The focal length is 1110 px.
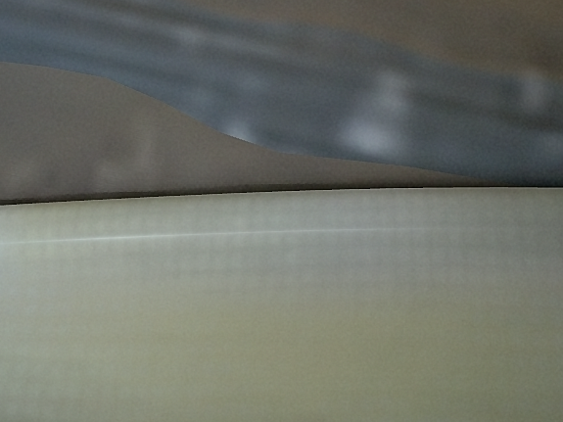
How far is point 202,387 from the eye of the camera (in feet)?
0.254

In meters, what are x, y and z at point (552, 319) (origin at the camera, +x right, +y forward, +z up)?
(0.019, 0.078, -0.008)

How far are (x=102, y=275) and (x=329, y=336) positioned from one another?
1.8cm

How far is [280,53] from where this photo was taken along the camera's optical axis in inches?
3.65

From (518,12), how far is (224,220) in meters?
0.031

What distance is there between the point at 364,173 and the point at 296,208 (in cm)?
1.1

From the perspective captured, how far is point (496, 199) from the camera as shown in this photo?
0.082 m

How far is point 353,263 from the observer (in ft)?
0.268

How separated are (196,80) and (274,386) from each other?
29 mm

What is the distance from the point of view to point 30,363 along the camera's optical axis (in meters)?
0.079

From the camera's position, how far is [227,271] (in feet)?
0.270

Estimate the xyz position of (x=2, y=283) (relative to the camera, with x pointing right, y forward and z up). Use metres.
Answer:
(-0.021, 0.084, -0.005)

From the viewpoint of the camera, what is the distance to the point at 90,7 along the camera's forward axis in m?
0.094

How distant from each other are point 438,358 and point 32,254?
0.031 meters

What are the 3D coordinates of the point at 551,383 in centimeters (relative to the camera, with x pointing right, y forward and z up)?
(1.8, 7.6, -1.2)

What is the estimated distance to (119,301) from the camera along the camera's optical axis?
0.267 ft

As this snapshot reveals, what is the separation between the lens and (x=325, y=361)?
0.254 ft
